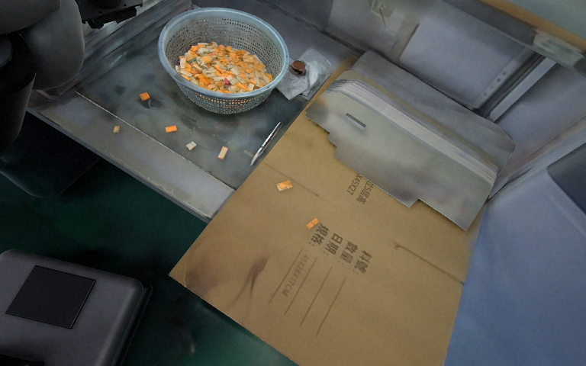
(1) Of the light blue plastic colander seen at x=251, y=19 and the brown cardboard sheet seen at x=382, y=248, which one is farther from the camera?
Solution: the light blue plastic colander
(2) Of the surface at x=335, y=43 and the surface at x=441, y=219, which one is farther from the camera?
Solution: the surface at x=335, y=43
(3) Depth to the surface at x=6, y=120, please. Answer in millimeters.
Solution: 194 mm
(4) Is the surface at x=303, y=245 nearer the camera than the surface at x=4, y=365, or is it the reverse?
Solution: the surface at x=303, y=245
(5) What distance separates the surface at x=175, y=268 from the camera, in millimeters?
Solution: 537 mm
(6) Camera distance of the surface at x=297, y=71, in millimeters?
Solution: 784 mm
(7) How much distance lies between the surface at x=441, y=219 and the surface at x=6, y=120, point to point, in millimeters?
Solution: 677 mm
